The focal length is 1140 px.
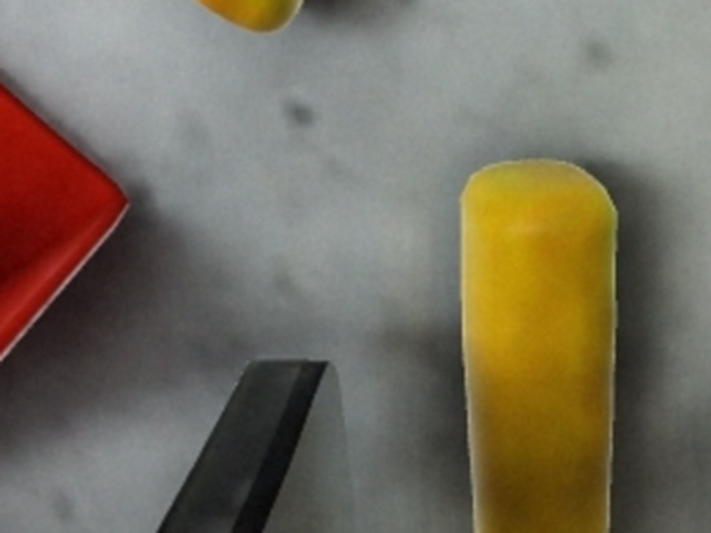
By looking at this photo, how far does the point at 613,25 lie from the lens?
0.098m

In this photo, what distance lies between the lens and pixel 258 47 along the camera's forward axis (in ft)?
0.344

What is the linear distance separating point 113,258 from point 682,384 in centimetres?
5.7

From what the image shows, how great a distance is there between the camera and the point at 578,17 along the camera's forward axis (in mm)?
98

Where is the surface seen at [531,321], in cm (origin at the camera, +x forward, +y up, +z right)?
(9.7, -0.5, 1.5)

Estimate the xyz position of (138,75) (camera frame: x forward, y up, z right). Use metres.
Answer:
(0.108, 0.017, -0.018)

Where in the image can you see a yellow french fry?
(523, 422)

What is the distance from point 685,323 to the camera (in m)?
0.108

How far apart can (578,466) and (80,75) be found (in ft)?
0.186

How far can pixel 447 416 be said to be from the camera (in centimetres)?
11.7

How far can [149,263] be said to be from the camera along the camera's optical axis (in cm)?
11.5

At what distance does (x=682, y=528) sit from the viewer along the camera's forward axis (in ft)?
0.386

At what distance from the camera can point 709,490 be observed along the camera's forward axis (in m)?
0.115
